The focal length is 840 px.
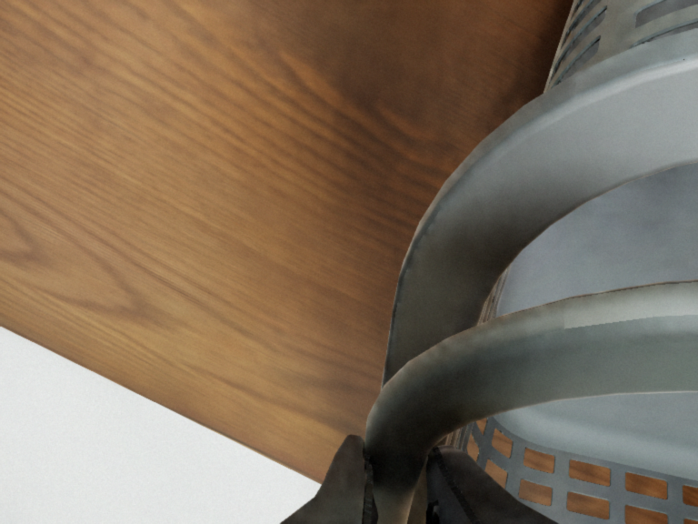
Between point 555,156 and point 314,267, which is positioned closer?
point 555,156

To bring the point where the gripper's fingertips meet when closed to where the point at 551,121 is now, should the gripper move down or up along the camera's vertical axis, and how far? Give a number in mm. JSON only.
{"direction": "up", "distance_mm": 61}

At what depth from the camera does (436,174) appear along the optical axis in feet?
1.561

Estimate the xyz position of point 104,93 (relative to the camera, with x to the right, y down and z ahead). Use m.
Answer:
(-0.144, -0.100, 0.493)

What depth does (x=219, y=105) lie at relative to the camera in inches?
18.89

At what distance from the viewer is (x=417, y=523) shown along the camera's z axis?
0.215 m

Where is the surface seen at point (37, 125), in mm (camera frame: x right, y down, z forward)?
(-195, -85, 522)

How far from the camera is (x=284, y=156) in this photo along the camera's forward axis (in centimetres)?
49.3

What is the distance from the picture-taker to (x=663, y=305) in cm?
9.0

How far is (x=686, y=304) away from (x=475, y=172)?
0.189 feet

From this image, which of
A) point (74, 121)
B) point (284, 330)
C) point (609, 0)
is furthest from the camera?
point (284, 330)

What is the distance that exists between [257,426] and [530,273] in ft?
0.984

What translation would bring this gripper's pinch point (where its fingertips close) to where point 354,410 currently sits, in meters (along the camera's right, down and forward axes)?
(-0.004, 0.075, 0.480)

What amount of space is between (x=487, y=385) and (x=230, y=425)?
1.963 ft

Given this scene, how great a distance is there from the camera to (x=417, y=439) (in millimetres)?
133

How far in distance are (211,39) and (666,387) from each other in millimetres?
395

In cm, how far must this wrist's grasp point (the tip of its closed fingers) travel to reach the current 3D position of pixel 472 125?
32.1

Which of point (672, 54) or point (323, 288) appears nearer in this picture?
point (672, 54)

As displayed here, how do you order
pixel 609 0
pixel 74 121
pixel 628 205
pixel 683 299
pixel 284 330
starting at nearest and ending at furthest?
pixel 683 299 < pixel 609 0 < pixel 628 205 < pixel 74 121 < pixel 284 330

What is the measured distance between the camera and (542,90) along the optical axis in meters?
0.427

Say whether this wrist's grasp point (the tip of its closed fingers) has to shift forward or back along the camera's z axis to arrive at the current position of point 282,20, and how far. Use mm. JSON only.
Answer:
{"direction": "forward", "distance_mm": 281}

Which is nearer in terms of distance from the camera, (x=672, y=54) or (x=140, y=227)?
(x=672, y=54)

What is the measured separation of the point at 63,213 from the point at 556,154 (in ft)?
1.607

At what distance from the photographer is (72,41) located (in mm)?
475

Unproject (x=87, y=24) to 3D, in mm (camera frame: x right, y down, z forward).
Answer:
(-145, -132, 465)

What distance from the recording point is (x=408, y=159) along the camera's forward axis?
1.555ft
